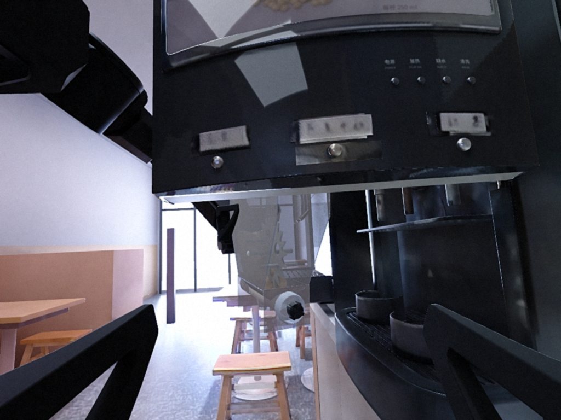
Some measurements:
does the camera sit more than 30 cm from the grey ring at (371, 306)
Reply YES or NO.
YES
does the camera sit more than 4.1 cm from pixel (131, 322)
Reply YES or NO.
YES
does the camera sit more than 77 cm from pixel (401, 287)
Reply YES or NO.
NO
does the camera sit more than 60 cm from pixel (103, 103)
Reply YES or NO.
NO
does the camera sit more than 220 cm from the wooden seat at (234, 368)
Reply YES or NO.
NO
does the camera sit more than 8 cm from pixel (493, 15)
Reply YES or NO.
YES
